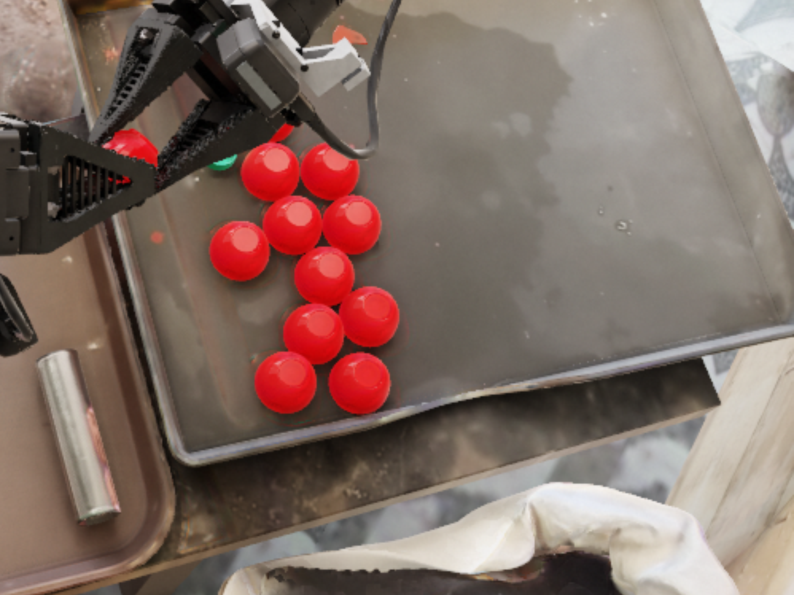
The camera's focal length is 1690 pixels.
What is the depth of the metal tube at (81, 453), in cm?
107.9
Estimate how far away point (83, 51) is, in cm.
121.4
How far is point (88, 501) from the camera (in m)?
1.060
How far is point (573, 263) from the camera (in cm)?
120.7
